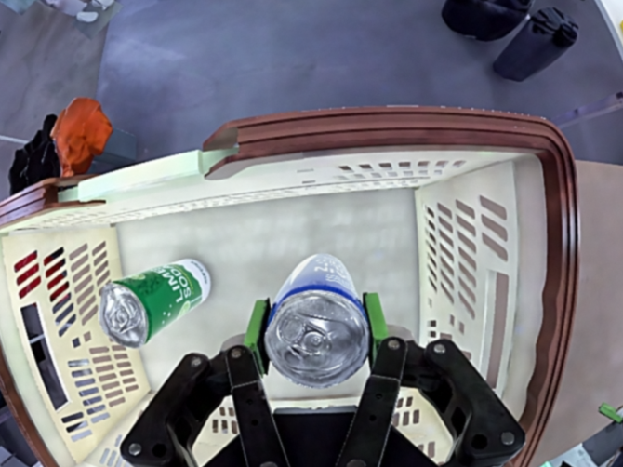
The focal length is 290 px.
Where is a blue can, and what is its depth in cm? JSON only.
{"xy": [305, 348], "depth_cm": 12.4}
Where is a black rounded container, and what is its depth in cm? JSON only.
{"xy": [479, 6], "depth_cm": 81.2}
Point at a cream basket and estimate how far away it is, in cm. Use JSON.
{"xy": [225, 216], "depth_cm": 29.5}
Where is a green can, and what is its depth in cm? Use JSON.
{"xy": [136, 313], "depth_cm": 17.4}
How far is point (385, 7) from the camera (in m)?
1.08
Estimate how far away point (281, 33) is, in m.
1.11
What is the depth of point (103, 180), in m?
0.10
